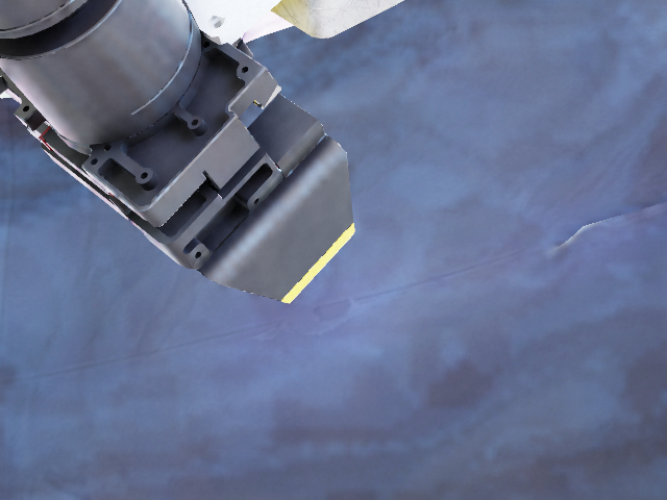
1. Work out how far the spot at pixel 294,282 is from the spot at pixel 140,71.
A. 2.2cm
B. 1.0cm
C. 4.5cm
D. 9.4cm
D. 9.4cm
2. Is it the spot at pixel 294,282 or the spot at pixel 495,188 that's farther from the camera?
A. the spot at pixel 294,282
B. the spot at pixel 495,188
B. the spot at pixel 495,188
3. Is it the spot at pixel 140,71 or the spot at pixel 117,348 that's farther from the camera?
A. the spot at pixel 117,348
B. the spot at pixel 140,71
A. the spot at pixel 117,348
